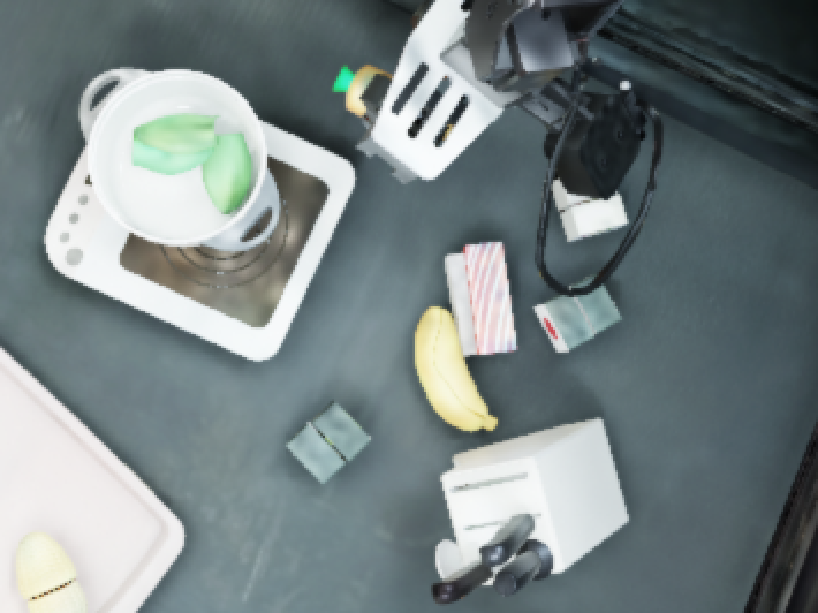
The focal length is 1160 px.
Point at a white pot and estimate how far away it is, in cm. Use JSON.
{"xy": [146, 210], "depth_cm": 79.8}
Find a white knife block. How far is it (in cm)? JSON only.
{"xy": [586, 478], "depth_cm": 76.4}
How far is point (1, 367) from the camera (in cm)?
80.5
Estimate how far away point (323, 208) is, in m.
0.812
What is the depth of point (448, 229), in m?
0.851
